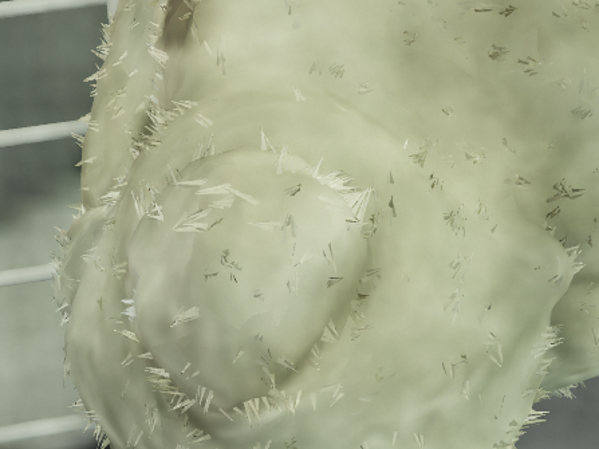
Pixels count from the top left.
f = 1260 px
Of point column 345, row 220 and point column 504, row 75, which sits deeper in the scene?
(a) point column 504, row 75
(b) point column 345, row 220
a
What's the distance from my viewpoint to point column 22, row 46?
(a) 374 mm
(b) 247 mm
a
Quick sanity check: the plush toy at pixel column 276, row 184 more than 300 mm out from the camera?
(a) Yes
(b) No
b
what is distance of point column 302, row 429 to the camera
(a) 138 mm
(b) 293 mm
a
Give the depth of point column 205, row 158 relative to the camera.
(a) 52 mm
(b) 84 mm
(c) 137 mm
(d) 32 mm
c
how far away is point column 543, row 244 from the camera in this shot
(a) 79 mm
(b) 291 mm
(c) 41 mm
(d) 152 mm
d
